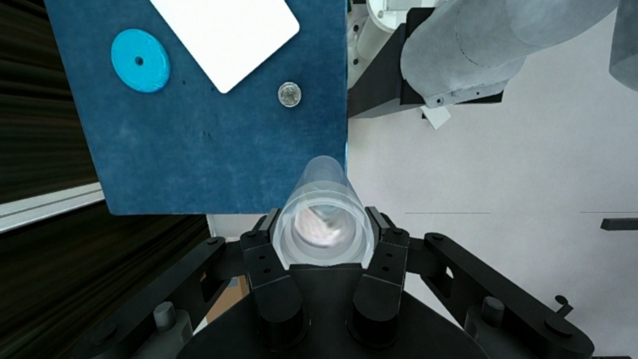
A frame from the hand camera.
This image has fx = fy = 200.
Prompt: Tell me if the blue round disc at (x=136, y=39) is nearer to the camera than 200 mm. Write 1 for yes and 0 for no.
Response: 0

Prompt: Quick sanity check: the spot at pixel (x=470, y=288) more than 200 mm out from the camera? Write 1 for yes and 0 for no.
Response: 0

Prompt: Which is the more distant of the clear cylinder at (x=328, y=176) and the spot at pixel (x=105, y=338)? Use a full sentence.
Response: Of the pair the clear cylinder at (x=328, y=176) and the spot at pixel (x=105, y=338), the one farther out is the clear cylinder at (x=328, y=176).

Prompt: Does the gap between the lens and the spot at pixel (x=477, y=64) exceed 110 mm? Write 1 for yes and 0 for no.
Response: 1

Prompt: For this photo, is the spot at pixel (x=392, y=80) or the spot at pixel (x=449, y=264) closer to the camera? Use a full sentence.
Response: For the spot at pixel (x=392, y=80) versus the spot at pixel (x=449, y=264), closer to the camera is the spot at pixel (x=449, y=264).

